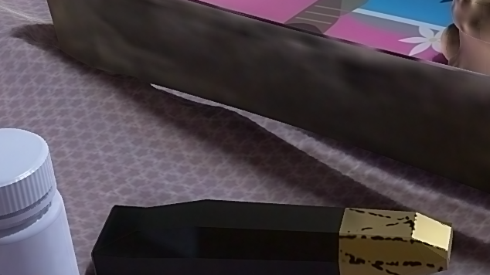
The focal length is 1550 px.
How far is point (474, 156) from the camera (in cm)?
38.5
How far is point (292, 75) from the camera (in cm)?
42.3
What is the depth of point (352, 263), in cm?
36.8
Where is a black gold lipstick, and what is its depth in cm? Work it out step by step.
Pixel: (294, 262)
Opposite edges: (95, 244), (362, 252)
Size in the image = √((362 - 95)² + (252 - 244)²) = 267 px
Real size ≈ 6.7 cm
Distance = focal length · real size / size in the image = 1550 · 6.7 / 267 = 38.9 cm
